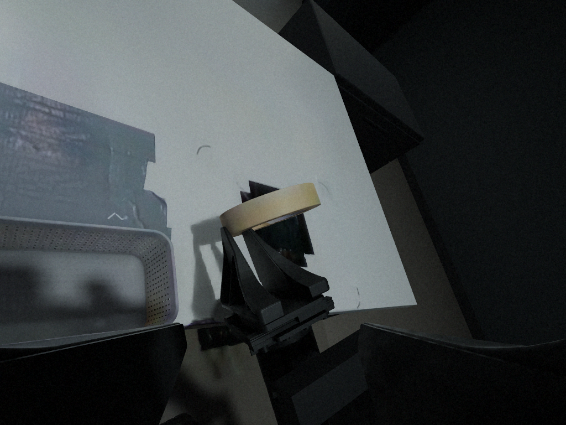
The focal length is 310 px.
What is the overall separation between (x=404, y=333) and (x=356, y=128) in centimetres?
156.6

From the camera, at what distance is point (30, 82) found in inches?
13.69

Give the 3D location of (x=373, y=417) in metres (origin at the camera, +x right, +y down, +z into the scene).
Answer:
(0.065, 0.147, 0.224)

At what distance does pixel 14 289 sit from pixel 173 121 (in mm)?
295

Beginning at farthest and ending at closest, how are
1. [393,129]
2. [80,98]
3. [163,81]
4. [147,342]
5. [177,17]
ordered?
[393,129], [177,17], [163,81], [80,98], [147,342]

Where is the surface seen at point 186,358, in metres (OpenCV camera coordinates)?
(-0.331, 0.502, 1.074)

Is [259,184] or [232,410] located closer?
[259,184]

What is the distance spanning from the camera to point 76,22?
16.80 inches

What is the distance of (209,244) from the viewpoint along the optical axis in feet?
1.363

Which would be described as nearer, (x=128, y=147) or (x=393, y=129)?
(x=128, y=147)

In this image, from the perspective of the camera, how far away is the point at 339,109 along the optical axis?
0.961 meters

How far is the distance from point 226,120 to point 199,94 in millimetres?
61

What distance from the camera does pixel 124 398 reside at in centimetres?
7.2

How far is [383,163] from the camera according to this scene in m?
1.908

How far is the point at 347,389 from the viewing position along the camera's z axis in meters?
0.203

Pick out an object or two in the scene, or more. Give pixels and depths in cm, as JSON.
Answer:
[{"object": "beige tape", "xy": [295, 195], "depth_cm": 30.2}]

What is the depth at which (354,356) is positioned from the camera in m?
0.209

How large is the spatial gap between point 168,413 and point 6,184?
940 millimetres
